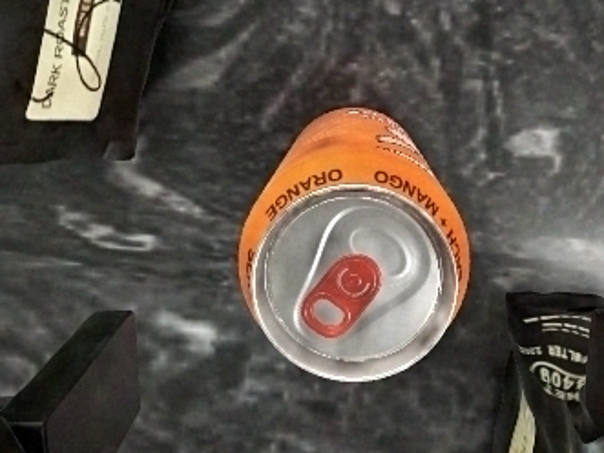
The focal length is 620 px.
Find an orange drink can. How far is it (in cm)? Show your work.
Pixel: (318, 282)
Opposite edges: (284, 157), (419, 359)
Size in pixels = √((419 - 284)² + (359 - 157)²) = 243 px
True size ≈ 7.0 cm
Depth = focal length × true size / size in pixels = 620 × 7.0 / 243 = 17.9 cm
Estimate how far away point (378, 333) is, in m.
0.168
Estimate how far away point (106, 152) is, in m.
0.273
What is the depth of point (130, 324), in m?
0.115
